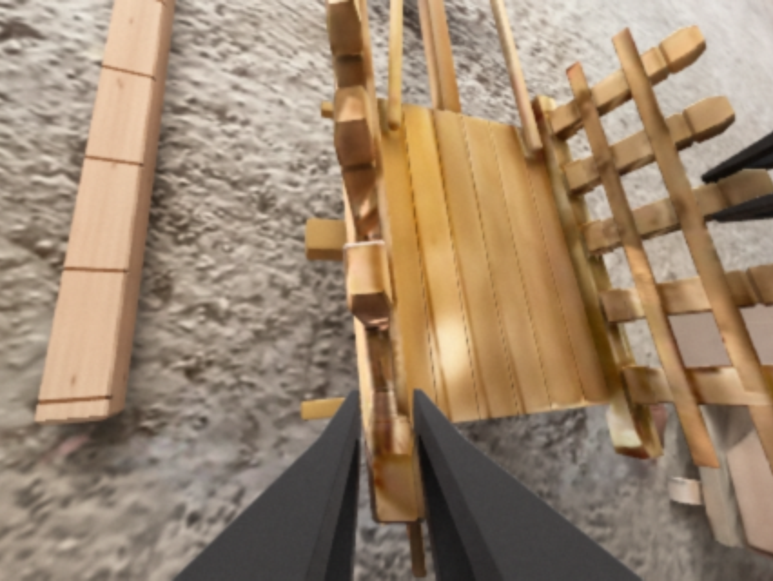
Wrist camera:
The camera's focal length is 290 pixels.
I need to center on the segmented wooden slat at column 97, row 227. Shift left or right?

left

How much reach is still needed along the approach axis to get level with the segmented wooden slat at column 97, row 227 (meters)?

0.106 meters

